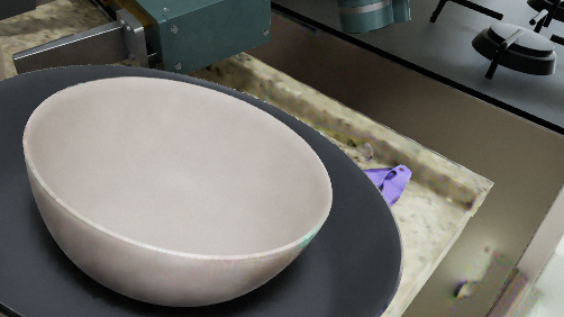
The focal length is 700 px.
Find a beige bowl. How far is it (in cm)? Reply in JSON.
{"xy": [216, 202], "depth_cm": 40.1}
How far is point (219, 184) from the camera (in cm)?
40.3
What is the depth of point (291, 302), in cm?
36.2
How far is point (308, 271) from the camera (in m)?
0.385
